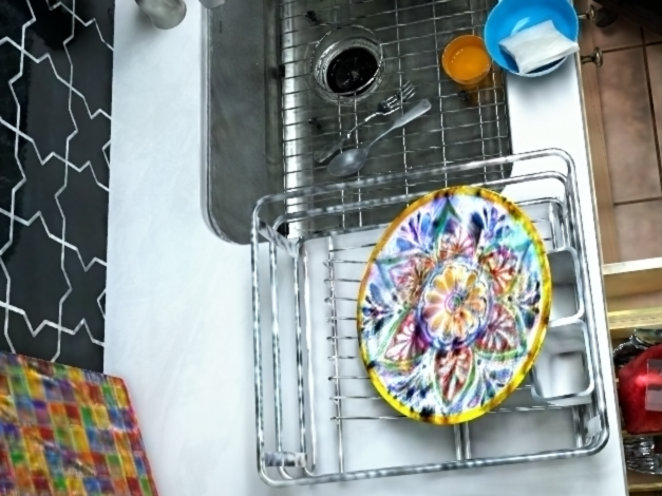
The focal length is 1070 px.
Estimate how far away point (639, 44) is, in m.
2.320
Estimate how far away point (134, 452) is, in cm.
131.1
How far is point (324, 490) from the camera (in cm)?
126.5
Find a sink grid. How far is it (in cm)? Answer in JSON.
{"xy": [310, 15], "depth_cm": 171.8}
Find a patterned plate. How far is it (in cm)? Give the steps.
Location: (481, 303)
Edge pixels: (454, 187), (454, 423)
Apparent span = 423 - 187 = 236 px
Actual span ~ 26.7 cm
Distance = focal length * actual span / apparent span = 1070 * 26.7 / 236 = 121.1 cm
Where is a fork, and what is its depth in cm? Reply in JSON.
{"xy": [661, 451], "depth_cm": 135.2}
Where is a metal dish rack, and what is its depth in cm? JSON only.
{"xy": [599, 431], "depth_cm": 109.4}
